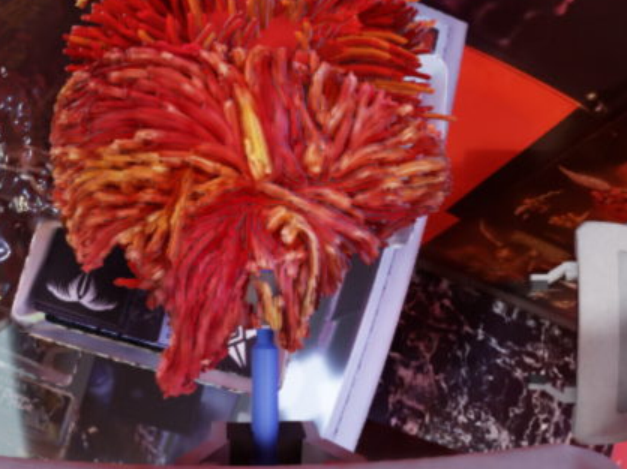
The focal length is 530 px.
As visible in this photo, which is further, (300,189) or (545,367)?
(545,367)

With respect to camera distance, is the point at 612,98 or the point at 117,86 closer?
the point at 117,86

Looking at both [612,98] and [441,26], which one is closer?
[441,26]

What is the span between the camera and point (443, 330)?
144.9 cm

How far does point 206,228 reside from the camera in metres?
0.146

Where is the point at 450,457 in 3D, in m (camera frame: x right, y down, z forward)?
(0.041, 0.062, 0.138)

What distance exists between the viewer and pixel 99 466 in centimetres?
12.0

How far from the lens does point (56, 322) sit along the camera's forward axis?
1.131 feet

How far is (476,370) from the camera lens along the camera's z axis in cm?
143.9

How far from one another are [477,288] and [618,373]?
1.111 meters

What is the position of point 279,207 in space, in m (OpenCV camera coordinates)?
(-0.009, -0.008, 0.146)

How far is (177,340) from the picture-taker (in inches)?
6.51

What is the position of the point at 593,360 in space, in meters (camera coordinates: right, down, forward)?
(0.253, 0.103, 0.415)

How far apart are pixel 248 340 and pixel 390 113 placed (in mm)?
254

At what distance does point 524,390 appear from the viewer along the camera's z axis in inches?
57.19

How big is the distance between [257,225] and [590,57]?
59.3 centimetres

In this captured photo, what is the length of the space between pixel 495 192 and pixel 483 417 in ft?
2.460

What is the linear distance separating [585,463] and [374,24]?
0.501 ft

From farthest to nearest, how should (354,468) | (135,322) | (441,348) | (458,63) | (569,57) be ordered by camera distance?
(441,348) > (569,57) > (458,63) > (135,322) > (354,468)

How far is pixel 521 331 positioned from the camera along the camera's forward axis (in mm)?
1493

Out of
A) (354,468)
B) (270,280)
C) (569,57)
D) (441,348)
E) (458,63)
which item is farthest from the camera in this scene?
(441,348)

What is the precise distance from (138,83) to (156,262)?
5.4cm

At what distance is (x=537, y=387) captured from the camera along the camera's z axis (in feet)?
1.440
